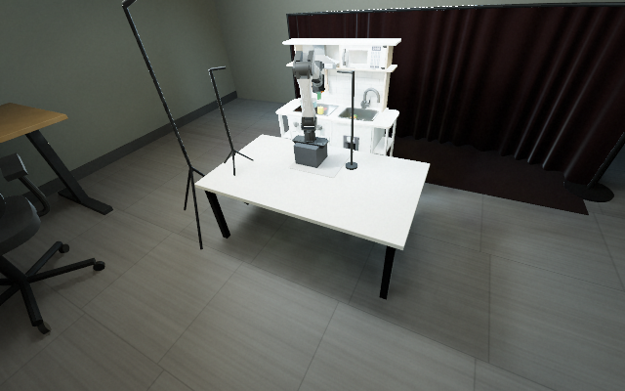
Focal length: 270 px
farther object (the point at x=275, y=151 | the point at x=258, y=180): point at x=275, y=151
the point at x=464, y=304 distance from lens (feet): 4.2
depth margin the point at x=491, y=109 over the point at x=390, y=63 (feet): 1.7
the point at x=320, y=285 distance from viewpoint (feet): 4.7
the point at x=141, y=315 depth from viewpoint (feet): 4.5
the point at x=491, y=109 → the point at x=275, y=151 length (feet): 5.7
